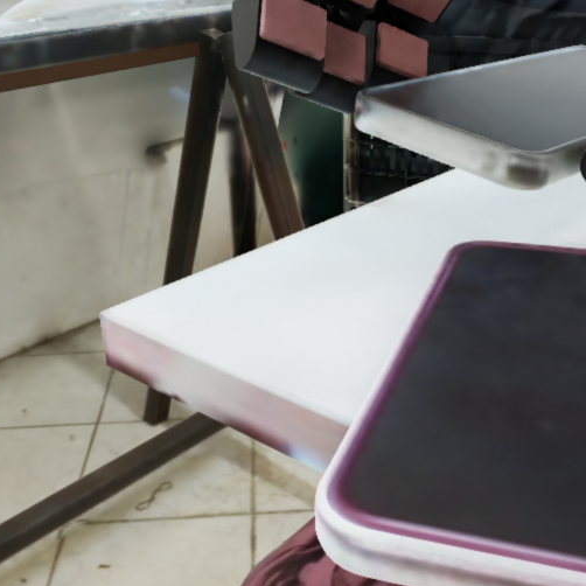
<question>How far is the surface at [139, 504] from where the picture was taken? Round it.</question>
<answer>146 centimetres</answer>
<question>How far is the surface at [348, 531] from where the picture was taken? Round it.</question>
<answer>15 centimetres</answer>
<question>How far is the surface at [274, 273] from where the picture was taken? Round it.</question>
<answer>29 centimetres</answer>
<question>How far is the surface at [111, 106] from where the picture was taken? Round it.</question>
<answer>203 centimetres</answer>
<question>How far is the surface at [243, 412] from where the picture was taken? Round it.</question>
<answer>23 centimetres</answer>
